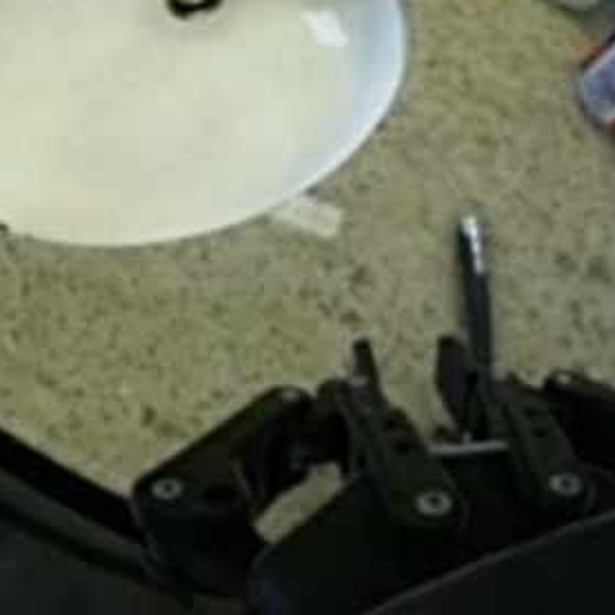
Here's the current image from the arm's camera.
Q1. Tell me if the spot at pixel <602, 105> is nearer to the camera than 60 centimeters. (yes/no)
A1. yes

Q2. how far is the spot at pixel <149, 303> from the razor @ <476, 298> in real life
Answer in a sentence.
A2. I get 16.1 centimeters.

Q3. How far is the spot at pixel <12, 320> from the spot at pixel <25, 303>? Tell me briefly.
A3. Somewhere around 1.3 centimeters.

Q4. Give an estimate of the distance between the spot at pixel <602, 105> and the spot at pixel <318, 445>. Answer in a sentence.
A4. I get 27.0 centimeters.

